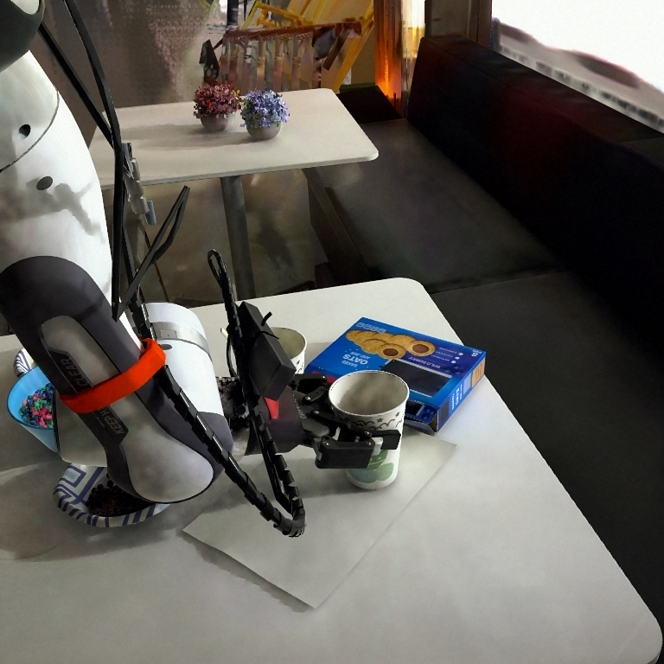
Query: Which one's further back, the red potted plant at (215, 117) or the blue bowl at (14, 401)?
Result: the red potted plant
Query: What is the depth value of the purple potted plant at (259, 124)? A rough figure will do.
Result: 6 feet
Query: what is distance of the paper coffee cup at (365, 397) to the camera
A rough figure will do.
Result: 3 feet
